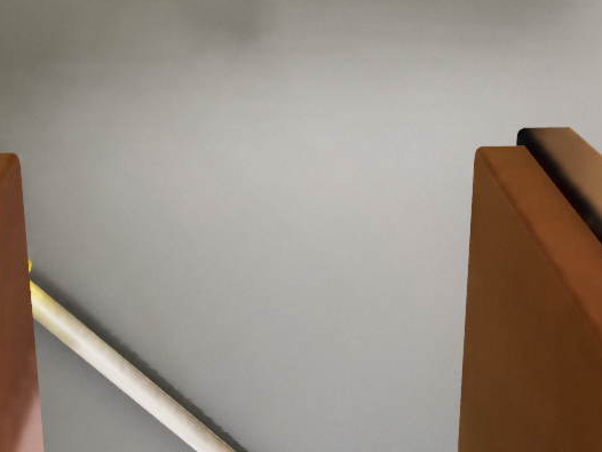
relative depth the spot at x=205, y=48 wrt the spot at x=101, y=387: -22 mm
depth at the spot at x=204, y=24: 147 mm
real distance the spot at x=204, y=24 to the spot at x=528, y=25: 46 mm
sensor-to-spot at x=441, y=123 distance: 160 mm
